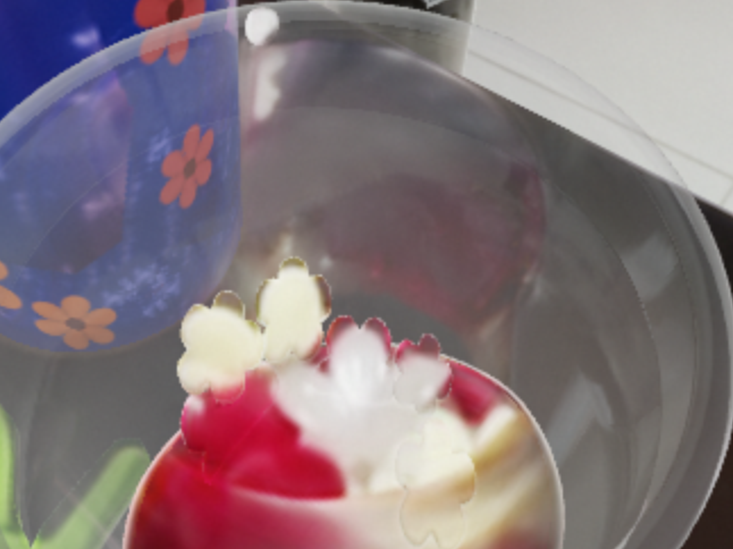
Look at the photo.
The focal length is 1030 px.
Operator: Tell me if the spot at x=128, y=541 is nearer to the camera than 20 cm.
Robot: yes
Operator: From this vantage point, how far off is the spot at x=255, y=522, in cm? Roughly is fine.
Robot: About 12 cm.
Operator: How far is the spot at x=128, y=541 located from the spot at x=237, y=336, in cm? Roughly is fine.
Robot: The distance is about 3 cm.
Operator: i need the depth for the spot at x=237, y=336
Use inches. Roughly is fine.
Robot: I'd estimate 5 in.
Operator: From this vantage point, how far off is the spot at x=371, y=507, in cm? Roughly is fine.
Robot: It's 12 cm away.
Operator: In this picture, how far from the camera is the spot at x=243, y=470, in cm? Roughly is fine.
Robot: The depth is 12 cm.
